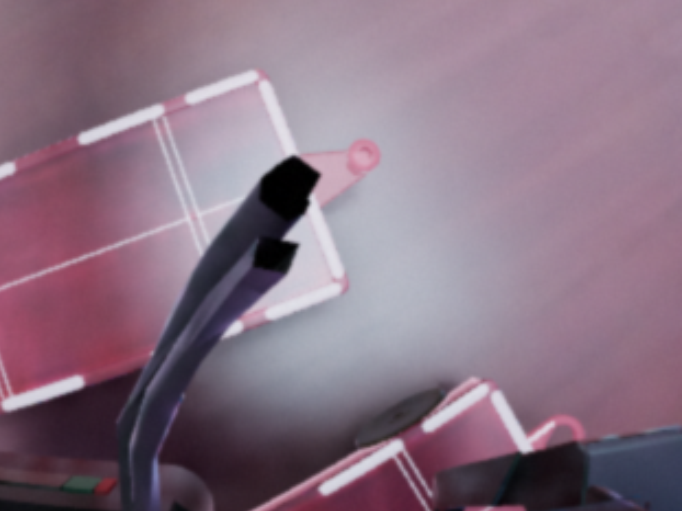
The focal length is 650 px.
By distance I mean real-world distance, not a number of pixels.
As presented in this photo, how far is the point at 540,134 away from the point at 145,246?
16.2 cm

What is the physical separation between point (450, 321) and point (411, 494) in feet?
0.241

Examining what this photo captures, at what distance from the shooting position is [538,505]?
0.335 ft

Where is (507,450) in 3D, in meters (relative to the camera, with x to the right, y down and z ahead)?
(0.054, 0.063, 0.200)

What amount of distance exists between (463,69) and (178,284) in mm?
144

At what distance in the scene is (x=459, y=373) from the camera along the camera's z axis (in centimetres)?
24.5

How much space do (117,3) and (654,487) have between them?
0.811 feet

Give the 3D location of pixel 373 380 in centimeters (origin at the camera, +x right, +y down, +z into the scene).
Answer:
(1.3, 4.7, 24.1)

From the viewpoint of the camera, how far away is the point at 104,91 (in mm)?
237

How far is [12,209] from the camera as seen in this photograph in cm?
18.7

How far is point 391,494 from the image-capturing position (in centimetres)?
19.4

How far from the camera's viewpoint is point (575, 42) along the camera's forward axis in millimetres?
262

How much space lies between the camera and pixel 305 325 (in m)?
0.240

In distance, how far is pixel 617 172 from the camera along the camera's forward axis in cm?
25.9

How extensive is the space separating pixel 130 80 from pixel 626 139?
0.208 metres

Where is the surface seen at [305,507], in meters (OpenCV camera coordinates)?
(-0.009, 0.078, 0.191)

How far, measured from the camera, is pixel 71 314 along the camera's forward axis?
187 millimetres
